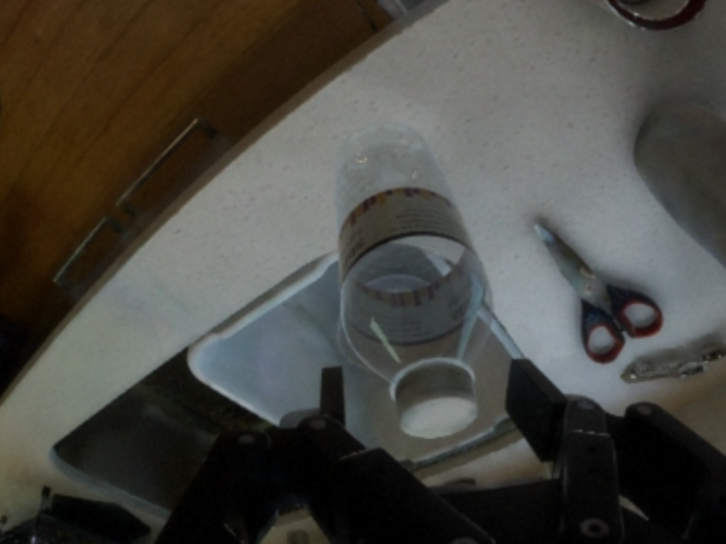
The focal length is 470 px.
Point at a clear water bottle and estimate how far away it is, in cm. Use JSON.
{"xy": [410, 318], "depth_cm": 16.4}
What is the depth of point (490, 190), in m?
0.307
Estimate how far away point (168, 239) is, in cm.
34.1
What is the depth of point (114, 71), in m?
1.015
